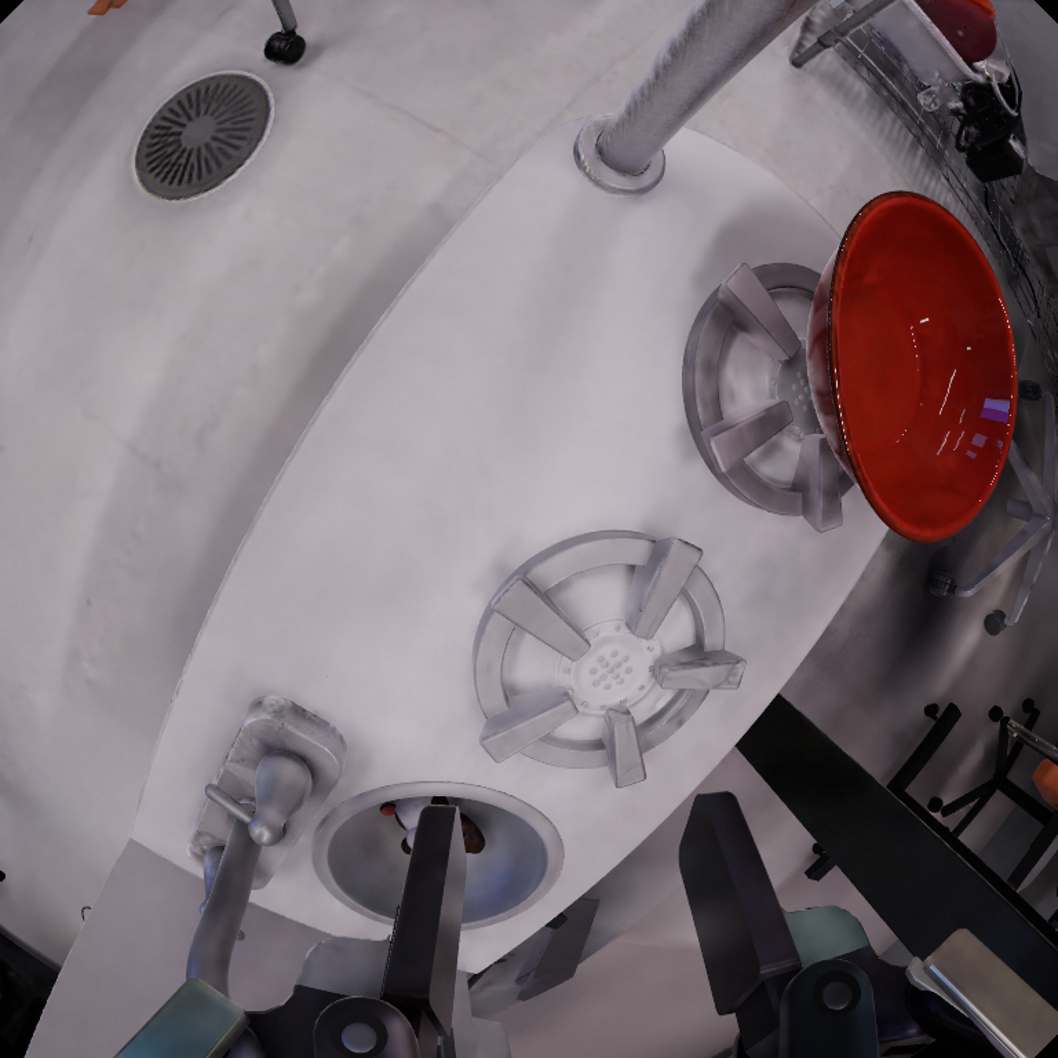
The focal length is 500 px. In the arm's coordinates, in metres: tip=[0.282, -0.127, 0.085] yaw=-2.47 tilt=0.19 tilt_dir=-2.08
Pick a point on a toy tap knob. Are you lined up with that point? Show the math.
Toy tap knob: at (285, 770)
Spot straight below the gripper: (491, 572)
Gap right in the picture ≈ -0.104 m
Gap up in the picture ≈ -0.084 m
Picture right, in the arm's axes = (cos(yaw), sin(yaw)) = (cos(-2.47), sin(-2.47)) = (-0.783, -0.622)
Picture up, in the arm's axes = (-sin(yaw), cos(yaw)) = (0.622, -0.783)
Move = gap right · picture right + gap up · picture up = -0.104 · (-0.783, -0.622) + (-0.084) · (0.622, -0.783) = (0.029, 0.130) m
New position = tip + move = (0.282, -0.127) + (0.029, 0.130) = (0.311, 0.003) m
Length of the move = √(0.029² + 0.130²) = 0.133 m
Lined up (within 0.02 m)? 0.133 ≥ 0.02, so no
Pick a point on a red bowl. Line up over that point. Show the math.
Red bowl: at (878, 365)
Spot straight below the gripper: (491, 572)
Gap right in the picture ≈ 0.196 m
Gap up in the picture ≈ 0.106 m
Picture right, in the arm's axes = (cos(yaw), sin(yaw)) = (cos(-2.47), sin(-2.47)) = (-0.783, -0.622)
Picture up, in the arm's axes = (-sin(yaw), cos(yaw)) = (0.622, -0.783)
Move = gap right · picture right + gap up · picture up = 0.196 · (-0.783, -0.622) + 0.106 · (0.622, -0.783) = (-0.088, -0.205) m
New position = tip + move = (0.282, -0.127) + (-0.088, -0.205) = (0.194, -0.332) m
Length of the move = √((-0.088)² + (-0.205)²) = 0.223 m
Already lined up (within 0.02 m)? 0.223 ≥ 0.02, so no
